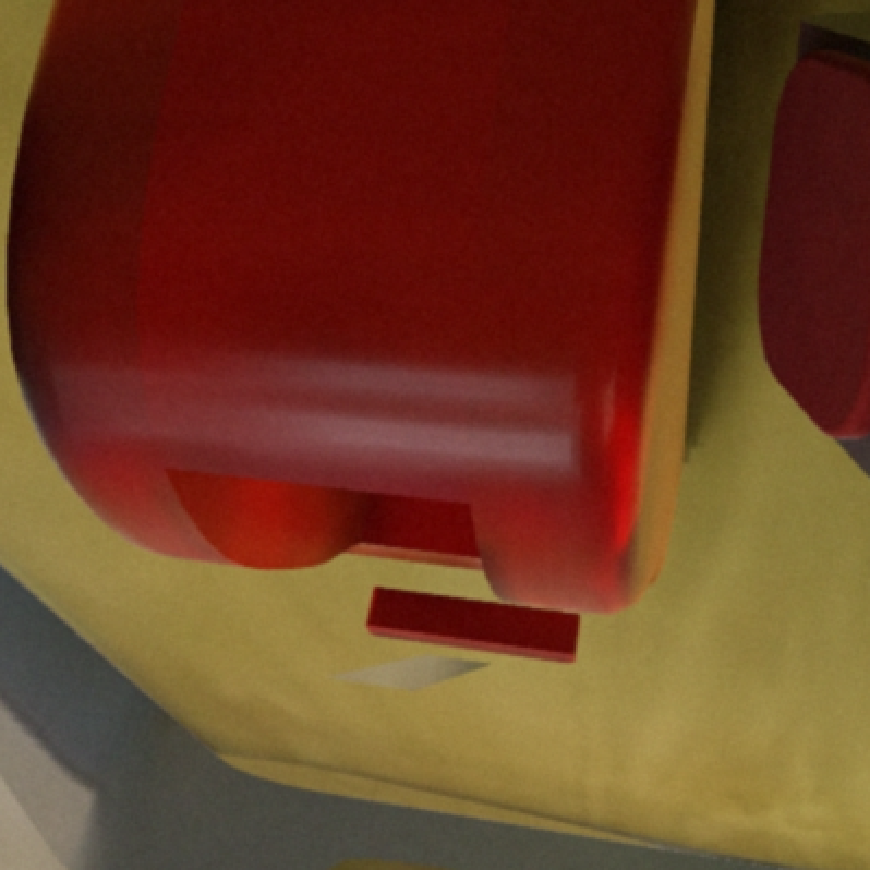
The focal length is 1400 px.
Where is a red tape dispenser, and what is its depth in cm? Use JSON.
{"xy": [225, 262], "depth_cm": 11.8}
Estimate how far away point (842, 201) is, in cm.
11.6
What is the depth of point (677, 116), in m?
0.114
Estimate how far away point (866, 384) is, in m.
0.112
